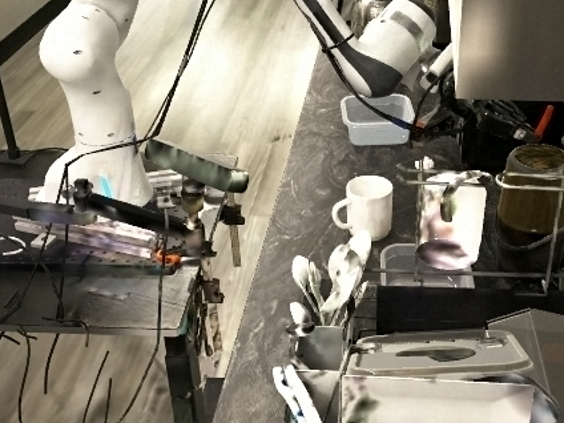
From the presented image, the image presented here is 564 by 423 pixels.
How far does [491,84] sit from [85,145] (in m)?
0.926

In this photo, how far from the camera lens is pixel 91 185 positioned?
5.174 ft

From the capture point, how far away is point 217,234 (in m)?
3.057

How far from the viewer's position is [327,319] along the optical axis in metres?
1.077

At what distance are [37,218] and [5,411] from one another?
1.354 meters

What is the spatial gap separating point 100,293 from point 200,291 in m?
0.180

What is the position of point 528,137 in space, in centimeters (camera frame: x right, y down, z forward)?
(41.6, -12.4, 138.5)

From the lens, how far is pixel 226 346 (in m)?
2.540

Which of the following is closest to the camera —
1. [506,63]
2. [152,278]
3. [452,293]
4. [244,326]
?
[506,63]

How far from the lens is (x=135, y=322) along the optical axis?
1458mm

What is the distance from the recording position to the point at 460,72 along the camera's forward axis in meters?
0.821

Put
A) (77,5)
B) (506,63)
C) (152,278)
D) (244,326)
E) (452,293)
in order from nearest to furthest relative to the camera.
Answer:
(506,63)
(452,293)
(244,326)
(77,5)
(152,278)

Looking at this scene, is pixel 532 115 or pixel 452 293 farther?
pixel 532 115

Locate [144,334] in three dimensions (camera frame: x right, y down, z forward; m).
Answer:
(-0.234, 0.210, 1.451)

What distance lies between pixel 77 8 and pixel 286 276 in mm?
577

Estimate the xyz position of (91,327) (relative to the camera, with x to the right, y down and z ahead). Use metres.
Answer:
(-0.325, 0.198, 1.456)

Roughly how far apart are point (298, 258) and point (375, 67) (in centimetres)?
41.3

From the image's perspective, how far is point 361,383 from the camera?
0.817 m

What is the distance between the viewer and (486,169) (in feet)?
5.320

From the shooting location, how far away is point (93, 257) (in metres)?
1.592

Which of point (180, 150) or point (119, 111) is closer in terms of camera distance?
point (180, 150)

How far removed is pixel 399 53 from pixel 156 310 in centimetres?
60.9
